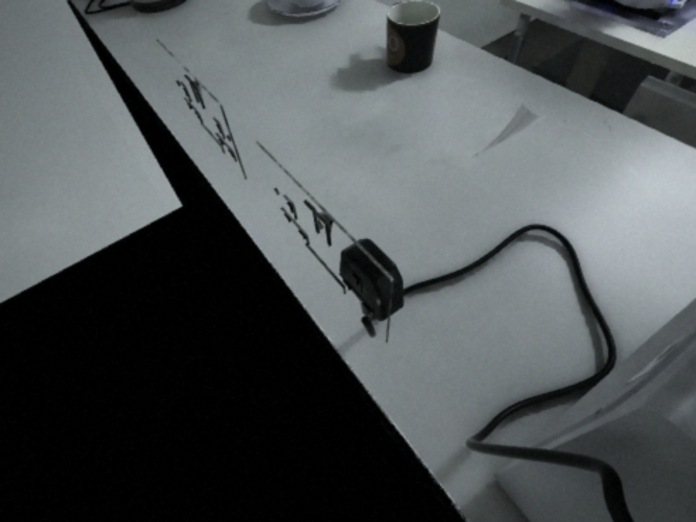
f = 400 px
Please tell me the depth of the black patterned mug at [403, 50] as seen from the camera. 693 mm from the camera.
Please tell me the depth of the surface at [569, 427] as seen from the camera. 253 mm from the camera.
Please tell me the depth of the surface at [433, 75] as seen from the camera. 725 mm from the camera.
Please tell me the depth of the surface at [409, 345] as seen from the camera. 445 mm from the camera.
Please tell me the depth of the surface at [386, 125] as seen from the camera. 654 mm from the camera.
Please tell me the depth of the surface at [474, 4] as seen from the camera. 2111 mm from the camera.
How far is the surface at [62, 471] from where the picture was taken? About 1189 mm.
